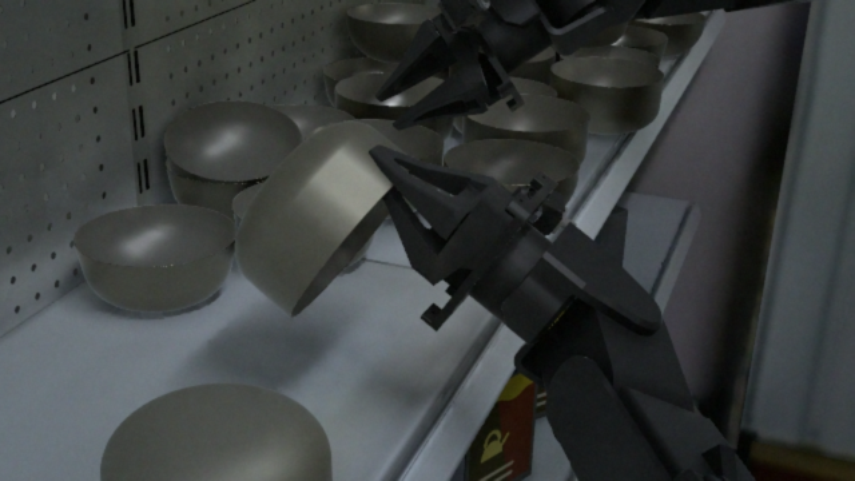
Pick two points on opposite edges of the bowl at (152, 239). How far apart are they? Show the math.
Actual span ≈ 11.5 cm
Edges: (79, 258), (233, 258)
Apparent span = 233 - 79 = 154 px
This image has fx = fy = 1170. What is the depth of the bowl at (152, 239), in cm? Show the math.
Depth = focal length × actual span / apparent span = 1170 × 11.5 / 154 = 87.4 cm
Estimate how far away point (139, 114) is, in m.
1.026
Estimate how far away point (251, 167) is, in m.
1.103
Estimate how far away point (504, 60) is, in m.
0.946
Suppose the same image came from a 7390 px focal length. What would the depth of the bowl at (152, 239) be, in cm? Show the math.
Depth = focal length × actual span / apparent span = 7390 × 11.5 / 154 = 551.9 cm
